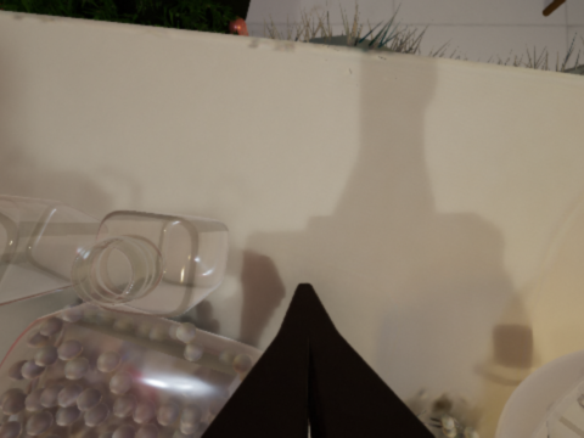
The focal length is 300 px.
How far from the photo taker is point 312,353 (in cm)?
6.6

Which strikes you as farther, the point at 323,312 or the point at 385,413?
the point at 323,312

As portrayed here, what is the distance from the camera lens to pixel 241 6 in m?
0.607

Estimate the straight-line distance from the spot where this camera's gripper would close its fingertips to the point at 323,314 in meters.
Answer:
0.028

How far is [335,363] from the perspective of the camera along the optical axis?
2.43 inches

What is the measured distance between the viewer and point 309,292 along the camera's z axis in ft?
0.320

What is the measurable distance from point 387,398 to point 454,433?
0.097 meters

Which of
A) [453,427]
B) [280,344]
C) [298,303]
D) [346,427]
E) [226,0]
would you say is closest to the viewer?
[346,427]

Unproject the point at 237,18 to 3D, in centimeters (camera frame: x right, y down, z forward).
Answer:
(-10.7, -40.0, 59.6)

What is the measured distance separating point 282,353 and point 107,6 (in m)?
0.599

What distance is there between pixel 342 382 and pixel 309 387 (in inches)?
1.52

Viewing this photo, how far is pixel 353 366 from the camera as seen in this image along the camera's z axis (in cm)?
6.0

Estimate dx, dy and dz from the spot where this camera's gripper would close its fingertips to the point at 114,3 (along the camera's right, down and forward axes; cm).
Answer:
(-29.0, -37.8, 38.0)

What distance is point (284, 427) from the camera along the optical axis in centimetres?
4.7

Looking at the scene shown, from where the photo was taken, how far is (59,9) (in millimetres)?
431

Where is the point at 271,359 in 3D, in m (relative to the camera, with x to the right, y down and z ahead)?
(-0.004, 0.030, 0.064)

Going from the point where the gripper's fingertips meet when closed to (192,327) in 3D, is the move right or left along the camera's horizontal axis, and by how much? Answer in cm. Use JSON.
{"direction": "left", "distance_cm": 4.2}

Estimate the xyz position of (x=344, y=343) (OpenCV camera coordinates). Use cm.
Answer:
(1.2, 2.9, 6.9)

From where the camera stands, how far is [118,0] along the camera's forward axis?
487 mm

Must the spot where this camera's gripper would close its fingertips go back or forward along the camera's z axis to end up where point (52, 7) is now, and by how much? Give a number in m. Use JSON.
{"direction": "forward", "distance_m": 0.318}

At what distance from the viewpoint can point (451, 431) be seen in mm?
117

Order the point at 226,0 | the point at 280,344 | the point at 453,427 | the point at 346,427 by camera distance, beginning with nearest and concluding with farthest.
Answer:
the point at 346,427, the point at 280,344, the point at 453,427, the point at 226,0

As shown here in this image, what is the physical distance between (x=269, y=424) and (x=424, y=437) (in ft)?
0.078

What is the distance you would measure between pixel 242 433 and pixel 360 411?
1.9cm

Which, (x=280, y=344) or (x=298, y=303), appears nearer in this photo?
(x=280, y=344)

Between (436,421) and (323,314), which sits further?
(436,421)
